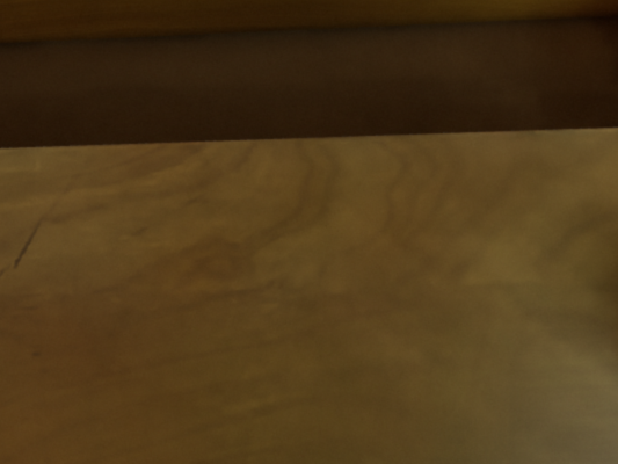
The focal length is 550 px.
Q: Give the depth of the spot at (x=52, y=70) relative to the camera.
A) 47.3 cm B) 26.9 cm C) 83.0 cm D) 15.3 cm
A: A
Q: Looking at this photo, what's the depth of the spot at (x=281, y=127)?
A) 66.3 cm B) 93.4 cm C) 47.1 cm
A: C
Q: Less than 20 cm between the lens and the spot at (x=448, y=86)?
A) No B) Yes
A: A
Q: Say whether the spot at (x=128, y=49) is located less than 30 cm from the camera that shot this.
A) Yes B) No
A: B
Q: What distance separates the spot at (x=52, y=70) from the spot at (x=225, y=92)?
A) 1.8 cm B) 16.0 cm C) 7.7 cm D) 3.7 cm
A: B
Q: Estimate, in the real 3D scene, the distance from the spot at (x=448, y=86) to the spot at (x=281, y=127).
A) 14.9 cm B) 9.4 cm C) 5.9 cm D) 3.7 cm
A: A
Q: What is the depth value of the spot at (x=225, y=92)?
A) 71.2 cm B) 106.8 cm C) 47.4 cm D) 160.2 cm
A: C
